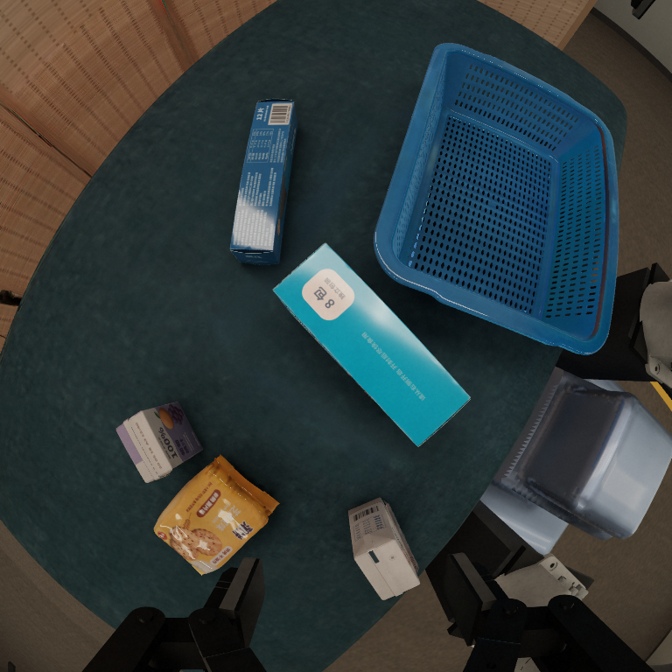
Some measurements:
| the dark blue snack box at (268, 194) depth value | 341 mm |
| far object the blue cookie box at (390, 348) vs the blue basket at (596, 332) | the blue basket |
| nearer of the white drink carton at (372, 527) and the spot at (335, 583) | the white drink carton at (372, 527) |
